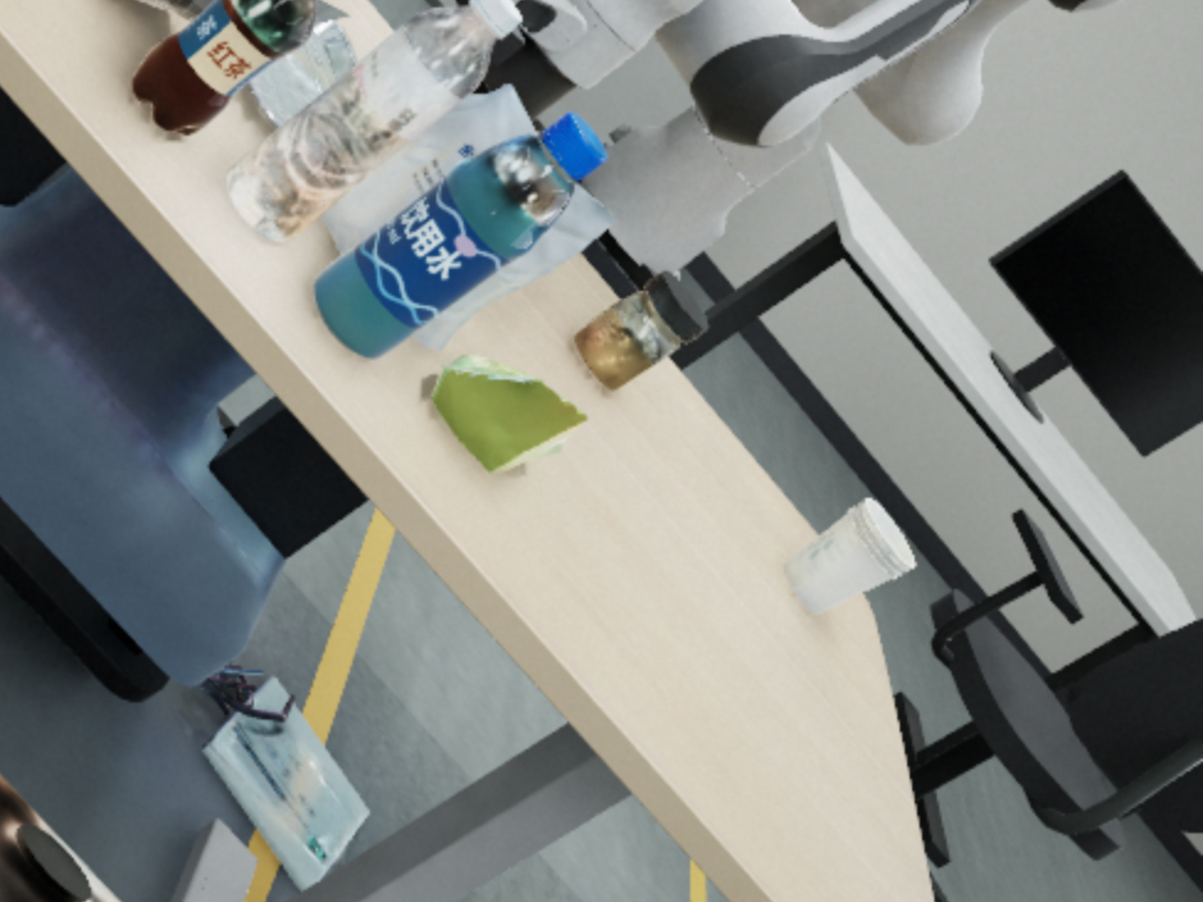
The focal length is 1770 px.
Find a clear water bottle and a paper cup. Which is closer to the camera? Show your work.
Clear water bottle: at (279, 213), depth ≈ 112.9 cm
Paper cup: at (844, 570), depth ≈ 159.8 cm
Compare the depths: 112.9 < 159.8
Closer: clear water bottle
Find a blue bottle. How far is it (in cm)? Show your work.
Location: (513, 208)
Edge pixels: (332, 334), (554, 158)
Size in the image = √((554 − 332)² + (334 − 158)²) = 283 px
Real size ≈ 18.1 cm
Distance = focal length × real size ÷ size in the image = 1770 × 18.1 ÷ 283 = 113.2 cm
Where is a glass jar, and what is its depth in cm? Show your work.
Location: (607, 353)
Edge pixels: (586, 367), (660, 317)
Size in the image = √((660 − 586)² + (367 − 317)²) = 89 px
Real size ≈ 7.7 cm
Distance = focal length × real size ÷ size in the image = 1770 × 7.7 ÷ 89 = 153.1 cm
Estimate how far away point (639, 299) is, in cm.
152.9
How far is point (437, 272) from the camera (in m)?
1.110
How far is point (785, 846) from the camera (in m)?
1.222
